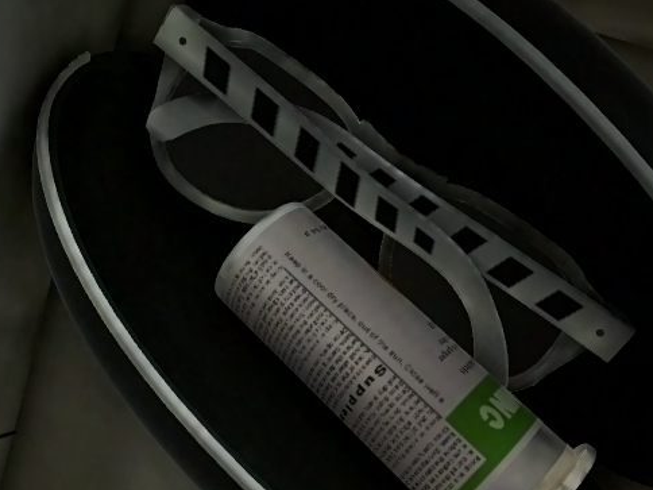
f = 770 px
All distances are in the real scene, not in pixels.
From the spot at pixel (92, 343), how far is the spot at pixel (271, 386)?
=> 55 mm
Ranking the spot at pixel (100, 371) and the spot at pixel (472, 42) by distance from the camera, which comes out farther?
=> the spot at pixel (100, 371)
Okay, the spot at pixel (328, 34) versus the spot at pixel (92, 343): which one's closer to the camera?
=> the spot at pixel (92, 343)
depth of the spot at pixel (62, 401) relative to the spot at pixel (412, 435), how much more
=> 41 mm
